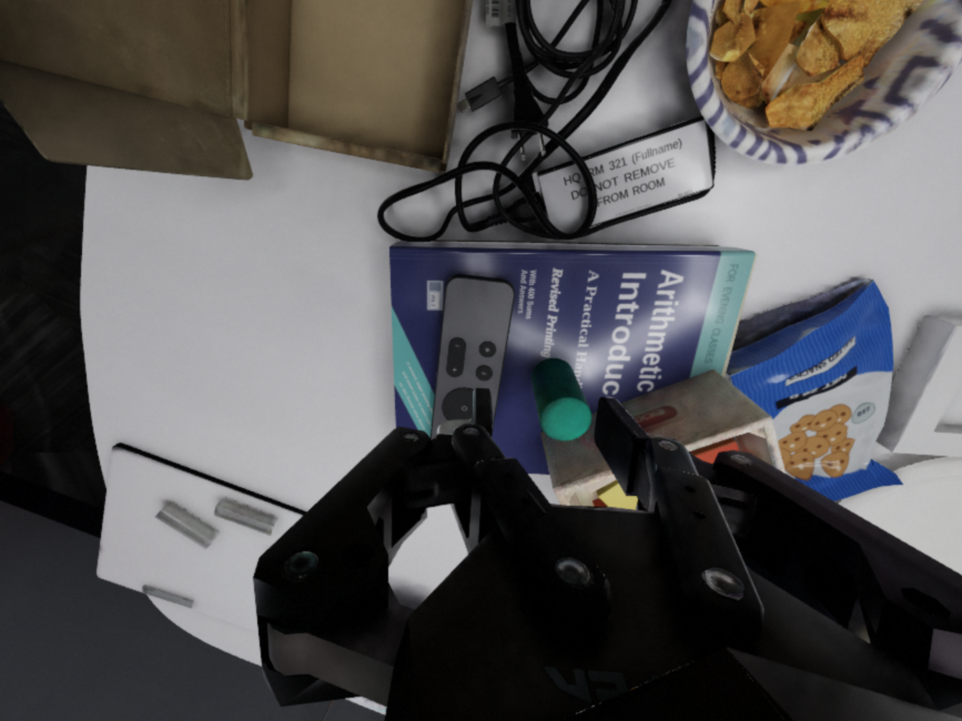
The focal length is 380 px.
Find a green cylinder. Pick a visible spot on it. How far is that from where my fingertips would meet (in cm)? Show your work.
Where the fingertips would meet: pixel (542, 412), depth ≈ 16.6 cm
Green cylinder: pixel (555, 416), depth ≈ 22.2 cm
Ahead = object depth - fingertip depth = 22.2 - 16.6 = 5.6 cm
Right of the fingertips ≈ 2.0 cm
Down from the fingertips ≈ 1.7 cm
Straight-line distance = √(ahead² + right² + down²) = √(5.6² + 2.0² + 1.7²) = 6.2 cm
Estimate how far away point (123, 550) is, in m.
0.417
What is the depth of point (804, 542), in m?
0.091
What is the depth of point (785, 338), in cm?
27.1
